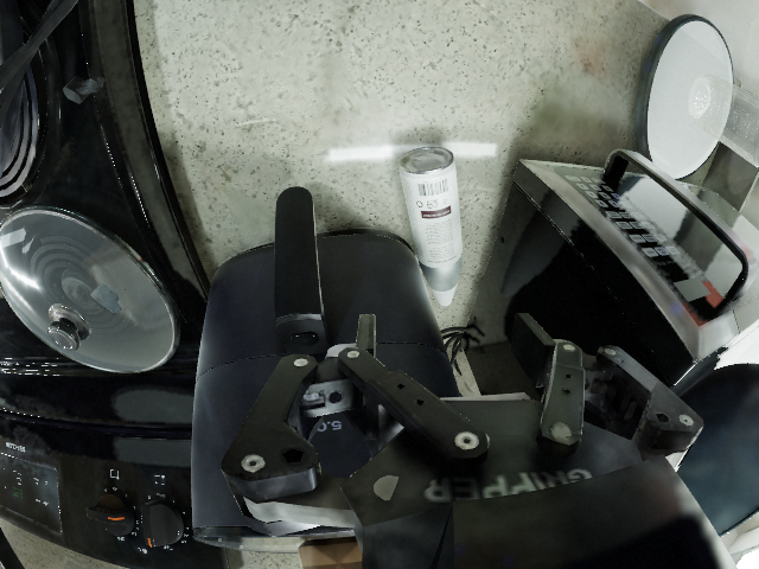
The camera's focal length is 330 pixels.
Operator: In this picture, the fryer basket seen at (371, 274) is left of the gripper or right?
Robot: Left
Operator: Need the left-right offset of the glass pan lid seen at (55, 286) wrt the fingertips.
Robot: Left by 35.8 centimeters
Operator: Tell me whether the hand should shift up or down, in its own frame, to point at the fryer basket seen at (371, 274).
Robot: Down
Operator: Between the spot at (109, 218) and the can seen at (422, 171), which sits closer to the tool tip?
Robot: The can seen at (422, 171)
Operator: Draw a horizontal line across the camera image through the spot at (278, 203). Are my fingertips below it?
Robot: Yes
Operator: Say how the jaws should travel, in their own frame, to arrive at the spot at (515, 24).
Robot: Right by 9.3 centimeters, up by 23.6 centimeters, forward by 13.3 centimeters
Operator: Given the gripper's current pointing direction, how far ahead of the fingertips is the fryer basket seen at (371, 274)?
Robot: About 14.3 centimeters
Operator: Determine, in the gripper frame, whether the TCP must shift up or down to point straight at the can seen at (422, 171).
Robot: Up
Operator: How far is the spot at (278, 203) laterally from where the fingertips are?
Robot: Left by 12.2 centimeters
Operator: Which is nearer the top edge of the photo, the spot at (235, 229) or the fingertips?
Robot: The spot at (235, 229)
